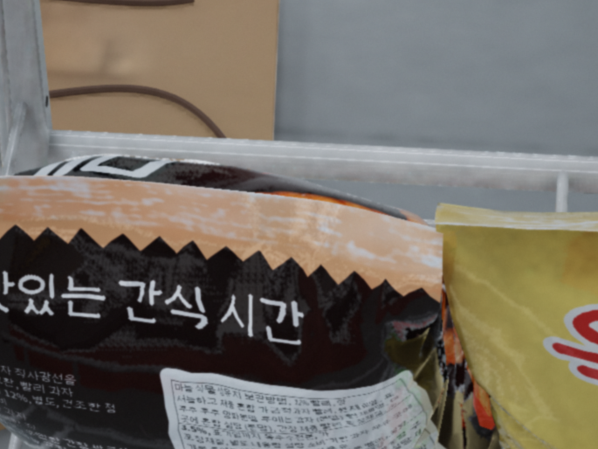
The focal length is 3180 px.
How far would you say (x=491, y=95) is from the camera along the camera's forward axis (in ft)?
8.013

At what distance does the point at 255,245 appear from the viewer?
31.12 inches

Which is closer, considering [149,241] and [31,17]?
[149,241]

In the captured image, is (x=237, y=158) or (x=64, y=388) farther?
(x=237, y=158)

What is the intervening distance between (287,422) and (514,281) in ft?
0.261

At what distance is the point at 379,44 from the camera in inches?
97.94

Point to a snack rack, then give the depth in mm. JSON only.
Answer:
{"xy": [14, 18], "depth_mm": 1014}

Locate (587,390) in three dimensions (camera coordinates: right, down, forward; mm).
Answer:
(72, 41, 796)

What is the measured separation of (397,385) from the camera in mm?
808

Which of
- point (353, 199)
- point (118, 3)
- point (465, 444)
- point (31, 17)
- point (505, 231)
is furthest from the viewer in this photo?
point (118, 3)

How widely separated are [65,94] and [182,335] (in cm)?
161.4

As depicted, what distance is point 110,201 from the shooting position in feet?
2.617

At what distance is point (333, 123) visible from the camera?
7.949 feet

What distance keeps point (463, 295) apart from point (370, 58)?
5.567 feet

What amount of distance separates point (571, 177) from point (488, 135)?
4.484 ft

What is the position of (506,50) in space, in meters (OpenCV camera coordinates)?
(0.162, -0.136, 2.480)

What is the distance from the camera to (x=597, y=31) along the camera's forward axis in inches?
98.22

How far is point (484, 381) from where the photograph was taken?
2.687ft
